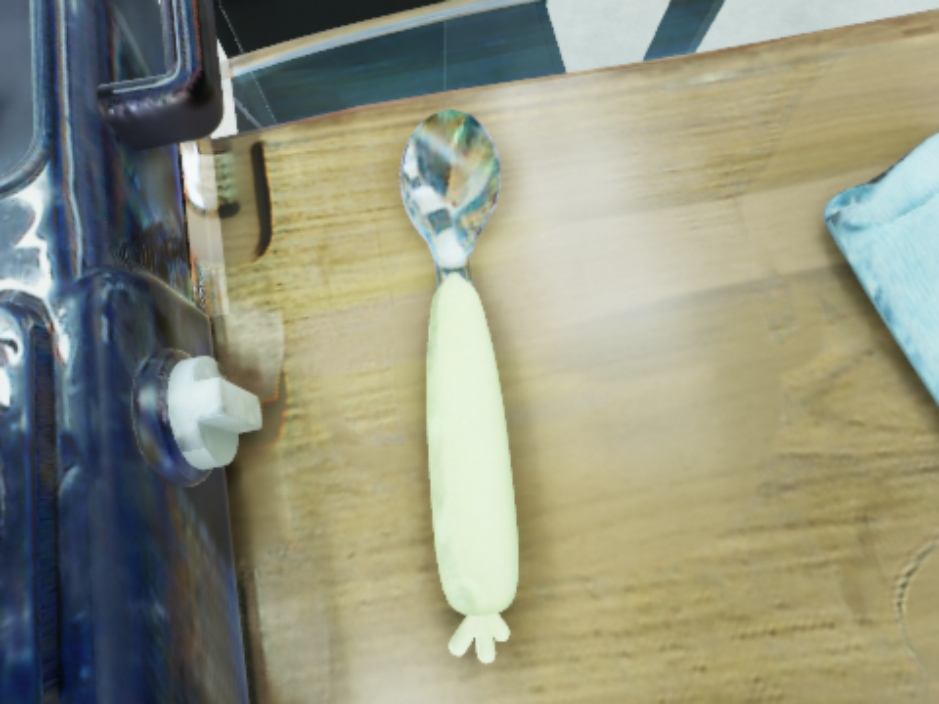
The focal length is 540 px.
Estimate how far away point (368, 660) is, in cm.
14.2
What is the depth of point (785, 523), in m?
0.149
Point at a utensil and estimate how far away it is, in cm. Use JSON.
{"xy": [435, 155], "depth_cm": 16.9}
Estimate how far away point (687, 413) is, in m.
0.156
